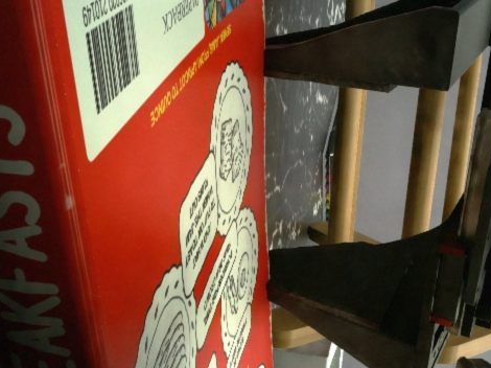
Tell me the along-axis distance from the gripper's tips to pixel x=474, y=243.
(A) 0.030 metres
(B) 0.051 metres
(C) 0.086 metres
(B) 0.051 metres
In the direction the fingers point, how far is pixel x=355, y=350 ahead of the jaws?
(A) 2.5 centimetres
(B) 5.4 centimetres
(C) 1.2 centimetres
(B) 5.4 centimetres
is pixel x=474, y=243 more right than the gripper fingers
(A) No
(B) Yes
(B) Yes
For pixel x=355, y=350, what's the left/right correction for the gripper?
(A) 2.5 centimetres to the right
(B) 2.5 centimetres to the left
(A) 2.5 centimetres to the right
